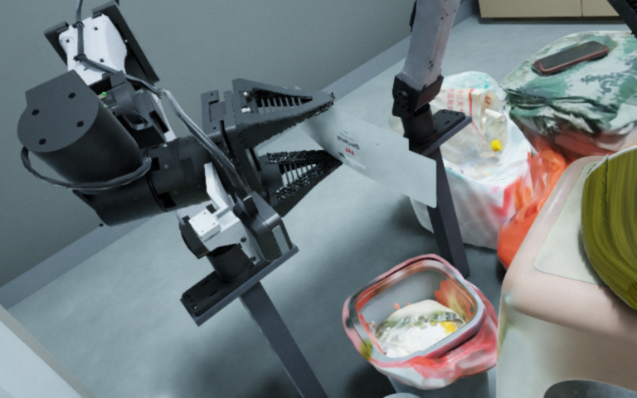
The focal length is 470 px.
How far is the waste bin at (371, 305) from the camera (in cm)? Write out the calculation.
Real size ≈ 29.9 cm
Edge pixels: (376, 277), (490, 394)
Apparent size = √((490 - 376)² + (394 - 277)²) = 163 px
Distance from the camera = focal length × real size / apparent size = 470 × 29.9 / 163 = 86.2 cm
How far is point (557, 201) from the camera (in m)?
0.588
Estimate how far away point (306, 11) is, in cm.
217.4
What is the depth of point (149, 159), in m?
0.362
